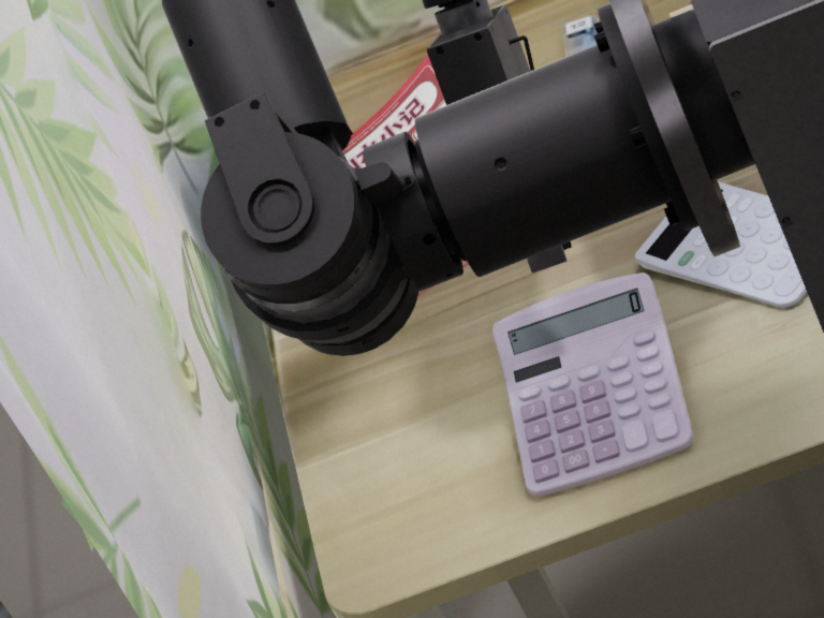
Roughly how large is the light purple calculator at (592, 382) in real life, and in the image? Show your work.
Physical span ≈ 11.8 cm
Endpoints: (509, 404), (674, 362)
Apparent span = √((674 - 509)² + (404 - 362)²) = 170 px
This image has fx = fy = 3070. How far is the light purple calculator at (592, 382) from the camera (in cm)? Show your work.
Distance from the camera = focal length · physical span / apparent span = 3070 · 11.8 / 170 = 213.1 cm
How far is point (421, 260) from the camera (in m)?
1.639
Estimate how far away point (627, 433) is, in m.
2.065
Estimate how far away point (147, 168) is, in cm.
227.0
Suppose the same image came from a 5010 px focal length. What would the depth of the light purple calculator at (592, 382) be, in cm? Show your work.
Distance from the camera = focal length · physical span / apparent span = 5010 · 11.8 / 170 = 347.8 cm
